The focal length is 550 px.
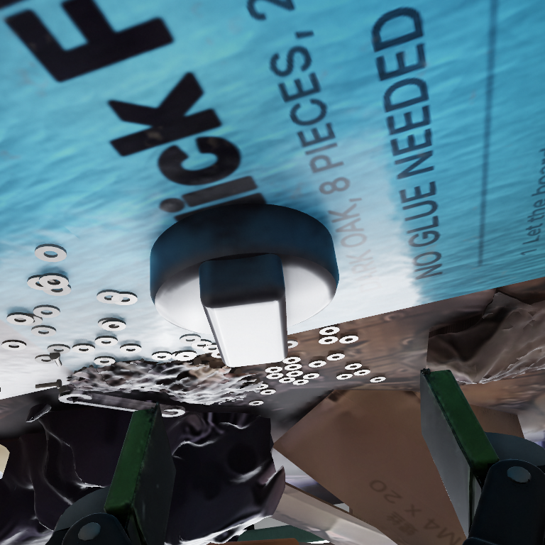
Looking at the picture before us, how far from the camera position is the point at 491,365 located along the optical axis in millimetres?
266

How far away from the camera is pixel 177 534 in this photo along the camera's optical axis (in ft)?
1.089

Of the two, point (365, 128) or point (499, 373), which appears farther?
point (499, 373)

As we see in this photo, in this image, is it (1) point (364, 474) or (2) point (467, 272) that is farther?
(1) point (364, 474)

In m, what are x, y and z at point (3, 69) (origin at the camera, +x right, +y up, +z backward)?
(-0.055, 0.042, -0.112)

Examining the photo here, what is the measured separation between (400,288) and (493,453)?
0.354ft

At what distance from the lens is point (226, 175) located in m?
0.149

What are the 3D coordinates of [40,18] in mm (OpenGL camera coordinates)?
(-44, 48, -103)

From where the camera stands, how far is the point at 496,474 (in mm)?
111

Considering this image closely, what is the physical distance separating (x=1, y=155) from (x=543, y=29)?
12.7 cm

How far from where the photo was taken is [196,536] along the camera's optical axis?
0.328 meters

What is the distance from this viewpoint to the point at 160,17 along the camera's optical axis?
0.106 metres

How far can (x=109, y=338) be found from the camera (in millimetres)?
229

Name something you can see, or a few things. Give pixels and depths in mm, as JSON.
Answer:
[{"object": "wrench", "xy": [113, 402], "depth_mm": 271}]

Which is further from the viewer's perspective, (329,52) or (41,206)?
(41,206)

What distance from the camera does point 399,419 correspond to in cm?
35.3

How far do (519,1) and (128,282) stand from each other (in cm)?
14.4

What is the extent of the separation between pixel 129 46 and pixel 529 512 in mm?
118
